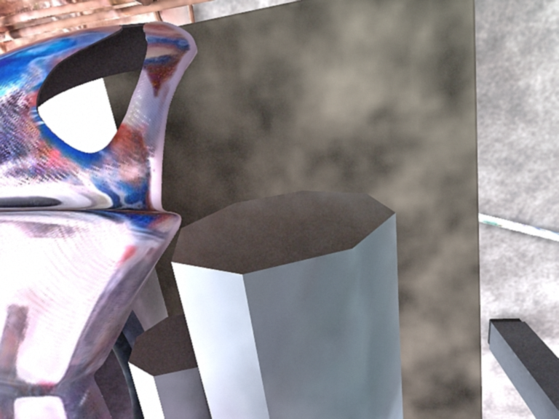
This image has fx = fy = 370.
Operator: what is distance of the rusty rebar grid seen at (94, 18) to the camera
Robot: Depth: 13.2 inches.
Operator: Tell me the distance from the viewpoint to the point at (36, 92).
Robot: I'd say 7.9 inches.
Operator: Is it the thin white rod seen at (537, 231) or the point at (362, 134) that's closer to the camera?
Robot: The point at (362, 134) sits closer.
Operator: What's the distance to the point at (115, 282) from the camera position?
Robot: I'd say 7.5 inches.
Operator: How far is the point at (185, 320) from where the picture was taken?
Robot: I'd estimate 2.8 inches.
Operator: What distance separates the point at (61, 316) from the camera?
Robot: Estimated at 7.3 inches.
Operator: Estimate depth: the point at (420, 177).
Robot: Estimated at 10.4 inches.
